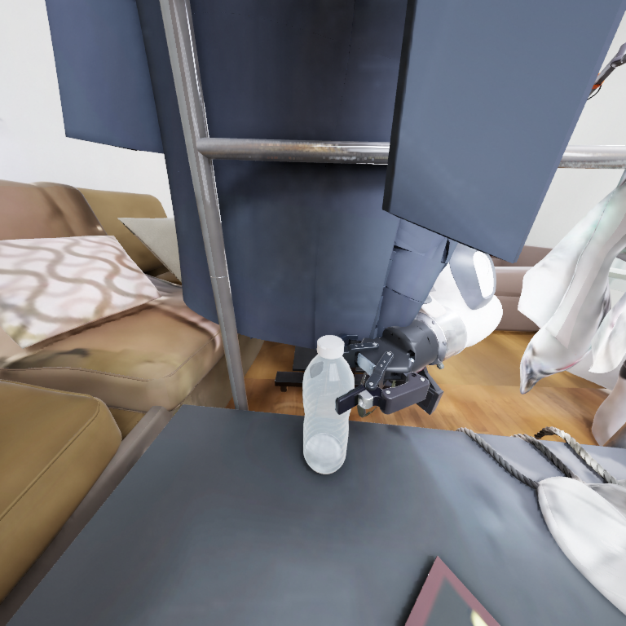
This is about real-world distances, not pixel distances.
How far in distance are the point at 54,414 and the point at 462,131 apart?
61.3 cm

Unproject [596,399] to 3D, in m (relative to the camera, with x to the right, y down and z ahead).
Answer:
(1.439, 0.441, 1.065)

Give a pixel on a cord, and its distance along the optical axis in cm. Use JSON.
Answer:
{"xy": [571, 473], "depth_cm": 30.9}

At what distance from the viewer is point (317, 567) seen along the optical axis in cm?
22.4

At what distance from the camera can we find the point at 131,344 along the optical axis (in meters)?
0.564

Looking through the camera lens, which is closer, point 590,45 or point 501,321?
point 590,45

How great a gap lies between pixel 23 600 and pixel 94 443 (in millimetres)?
184

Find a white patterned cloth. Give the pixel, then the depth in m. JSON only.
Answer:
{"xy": [588, 319], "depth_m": 0.305}

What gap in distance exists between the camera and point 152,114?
1.087 feet

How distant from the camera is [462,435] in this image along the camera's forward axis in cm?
36.8

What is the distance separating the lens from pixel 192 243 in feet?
1.202

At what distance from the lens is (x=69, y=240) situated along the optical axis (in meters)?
0.724

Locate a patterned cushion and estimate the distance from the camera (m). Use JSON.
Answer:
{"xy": [71, 284], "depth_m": 0.592}

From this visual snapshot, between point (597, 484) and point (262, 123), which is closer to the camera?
point (262, 123)

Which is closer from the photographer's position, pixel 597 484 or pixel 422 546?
pixel 422 546

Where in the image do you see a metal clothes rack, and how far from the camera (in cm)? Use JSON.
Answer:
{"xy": [193, 96], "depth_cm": 21.5}

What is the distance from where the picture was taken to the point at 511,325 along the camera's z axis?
1.554 m

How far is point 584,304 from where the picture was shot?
0.973 ft

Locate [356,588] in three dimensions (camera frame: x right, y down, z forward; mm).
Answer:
(44, 279, 212)

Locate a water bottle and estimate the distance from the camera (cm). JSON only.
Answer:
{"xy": [319, 406], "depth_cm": 23.2}

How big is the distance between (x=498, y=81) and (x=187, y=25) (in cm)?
29.7

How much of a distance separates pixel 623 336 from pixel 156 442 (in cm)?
67.4
